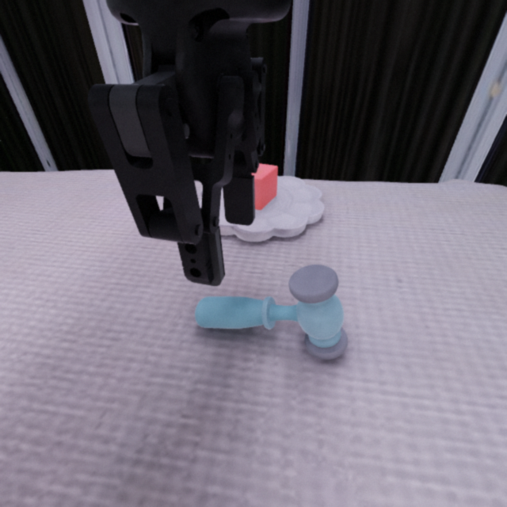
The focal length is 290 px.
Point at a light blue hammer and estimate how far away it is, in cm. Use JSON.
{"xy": [243, 312], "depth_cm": 22.7}
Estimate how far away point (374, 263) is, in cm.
31.9
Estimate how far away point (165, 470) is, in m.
0.173
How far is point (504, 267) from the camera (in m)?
0.308
